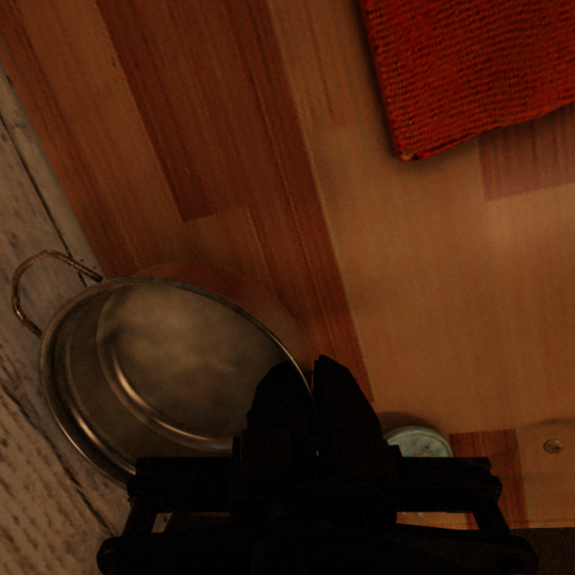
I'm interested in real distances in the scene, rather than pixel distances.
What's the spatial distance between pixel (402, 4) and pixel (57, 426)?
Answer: 18.0 centimetres
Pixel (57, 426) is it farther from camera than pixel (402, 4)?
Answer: yes
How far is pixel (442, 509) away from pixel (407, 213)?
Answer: 10.0 centimetres
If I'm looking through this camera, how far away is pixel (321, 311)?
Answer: 19.3 centimetres
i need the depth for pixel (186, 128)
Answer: 17.0 centimetres
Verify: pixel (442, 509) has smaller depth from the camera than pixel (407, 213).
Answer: yes
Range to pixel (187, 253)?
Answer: 19.3 centimetres
